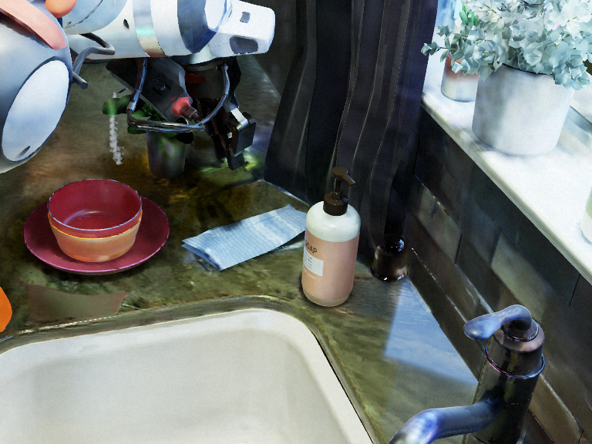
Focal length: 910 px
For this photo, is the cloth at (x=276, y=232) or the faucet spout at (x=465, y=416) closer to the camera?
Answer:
faucet spout
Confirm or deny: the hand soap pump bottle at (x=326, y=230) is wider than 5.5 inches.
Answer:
No.
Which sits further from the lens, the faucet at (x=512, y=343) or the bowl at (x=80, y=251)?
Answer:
bowl
